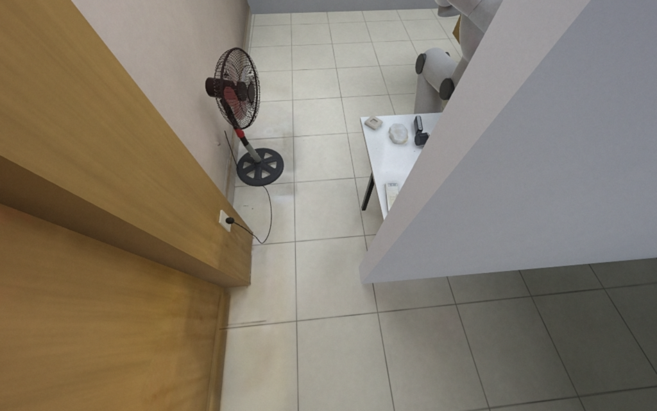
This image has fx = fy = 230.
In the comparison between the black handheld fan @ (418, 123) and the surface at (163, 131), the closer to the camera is the surface at (163, 131).
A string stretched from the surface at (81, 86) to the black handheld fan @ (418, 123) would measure 45.0 inches.
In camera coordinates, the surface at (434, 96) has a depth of 55.1 inches.
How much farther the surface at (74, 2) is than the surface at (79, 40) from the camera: 7.2 inches.
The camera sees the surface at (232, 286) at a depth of 57.7 inches.
